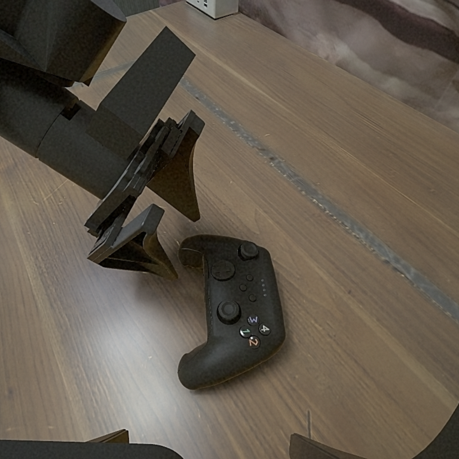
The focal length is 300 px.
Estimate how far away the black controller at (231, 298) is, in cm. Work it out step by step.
Real span ≈ 13.4 cm
Edges: (231, 237), (231, 378)
Apparent span = 378 - 237 = 141 px
Depth = focal length * real span / apparent span = 300 * 13.4 / 141 = 28.5 cm
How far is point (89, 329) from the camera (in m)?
0.312
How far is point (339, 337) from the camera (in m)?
0.299
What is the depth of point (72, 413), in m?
0.270
